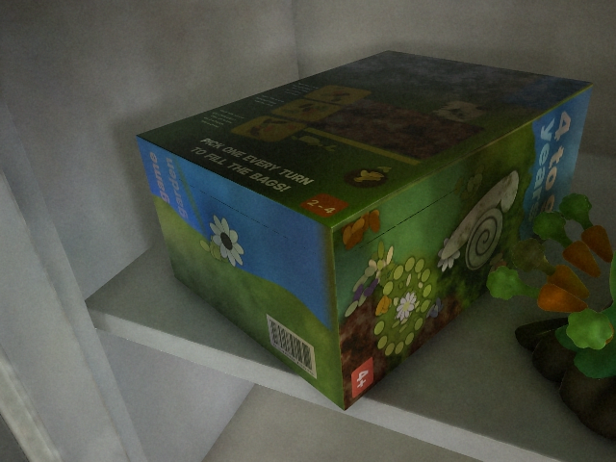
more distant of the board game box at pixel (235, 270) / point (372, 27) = Point (372, 27)
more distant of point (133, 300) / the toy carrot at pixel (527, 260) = Point (133, 300)
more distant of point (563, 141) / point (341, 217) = Point (563, 141)
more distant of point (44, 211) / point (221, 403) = Point (221, 403)
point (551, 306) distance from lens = 12 inches
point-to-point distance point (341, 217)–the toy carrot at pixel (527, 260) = 6 inches
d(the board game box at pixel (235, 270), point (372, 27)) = 15 inches
